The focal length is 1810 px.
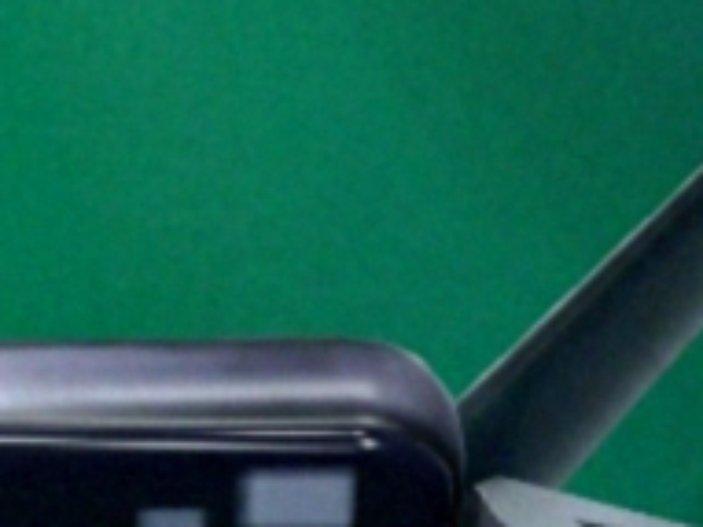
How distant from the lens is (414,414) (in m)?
0.115

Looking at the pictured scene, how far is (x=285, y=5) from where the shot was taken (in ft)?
0.746

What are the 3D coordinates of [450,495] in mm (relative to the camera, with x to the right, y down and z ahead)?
(6, 15, 118)

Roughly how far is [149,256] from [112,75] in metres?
0.031

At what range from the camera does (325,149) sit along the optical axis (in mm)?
209

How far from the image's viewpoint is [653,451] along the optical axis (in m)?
0.182

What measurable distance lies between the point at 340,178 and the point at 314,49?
0.075 feet

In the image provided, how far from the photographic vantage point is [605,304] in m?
0.132

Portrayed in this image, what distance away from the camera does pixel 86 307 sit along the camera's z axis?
190 mm

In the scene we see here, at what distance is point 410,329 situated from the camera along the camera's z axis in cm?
19.1

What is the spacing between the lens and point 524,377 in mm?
126

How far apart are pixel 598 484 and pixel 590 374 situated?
46 mm

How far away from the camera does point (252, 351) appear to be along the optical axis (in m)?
0.116

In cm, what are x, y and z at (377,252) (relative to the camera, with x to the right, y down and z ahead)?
(0.3, -0.1, 19.8)

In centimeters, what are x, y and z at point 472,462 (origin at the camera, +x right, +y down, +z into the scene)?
(0.8, 1.3, 12.2)
